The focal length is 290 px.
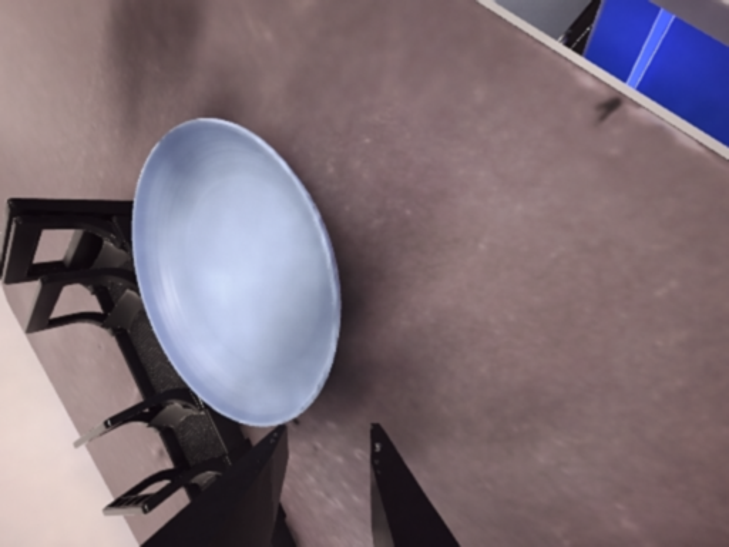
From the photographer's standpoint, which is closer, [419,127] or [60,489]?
[419,127]

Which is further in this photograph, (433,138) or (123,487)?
(123,487)

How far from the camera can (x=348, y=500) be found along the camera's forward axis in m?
0.205

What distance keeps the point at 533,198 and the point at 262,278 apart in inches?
6.47

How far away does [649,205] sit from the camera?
3.96 inches

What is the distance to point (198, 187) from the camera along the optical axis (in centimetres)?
21.1

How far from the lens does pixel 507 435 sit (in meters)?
0.140

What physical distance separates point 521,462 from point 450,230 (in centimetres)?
11.8

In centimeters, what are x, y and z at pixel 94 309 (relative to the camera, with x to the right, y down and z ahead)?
(-34.7, 4.7, 36.9)

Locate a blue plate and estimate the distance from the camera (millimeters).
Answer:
(257, 346), 216 millimeters

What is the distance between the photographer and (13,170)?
41.9cm

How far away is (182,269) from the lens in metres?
0.242

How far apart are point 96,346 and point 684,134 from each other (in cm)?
57.6

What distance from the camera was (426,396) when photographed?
0.158 m

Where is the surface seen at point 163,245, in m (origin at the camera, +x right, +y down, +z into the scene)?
(-0.166, -0.023, 0.235)

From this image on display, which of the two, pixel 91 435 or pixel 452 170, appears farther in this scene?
pixel 91 435

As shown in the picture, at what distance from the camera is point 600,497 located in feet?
0.412

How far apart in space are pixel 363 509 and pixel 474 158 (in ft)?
0.757
